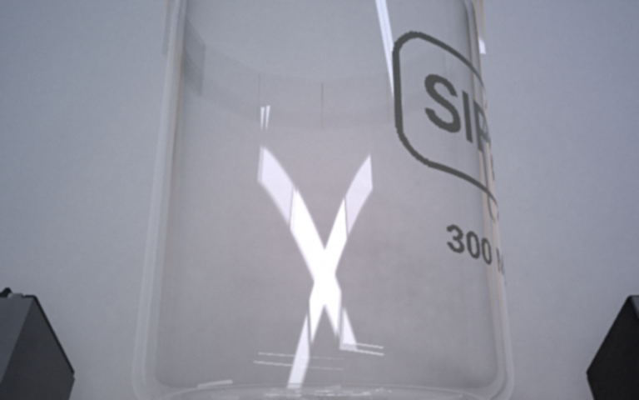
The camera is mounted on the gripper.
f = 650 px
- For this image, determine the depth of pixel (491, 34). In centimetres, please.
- Approx. 20.5 centimetres.
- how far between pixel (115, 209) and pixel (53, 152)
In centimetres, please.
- Approx. 2.7 centimetres.
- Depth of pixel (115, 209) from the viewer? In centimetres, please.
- Approx. 18.0 centimetres.
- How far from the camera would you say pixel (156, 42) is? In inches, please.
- Approx. 8.0 inches.
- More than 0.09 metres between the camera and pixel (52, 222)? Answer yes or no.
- Yes.
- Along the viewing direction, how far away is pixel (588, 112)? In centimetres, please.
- Approx. 19.3 centimetres.
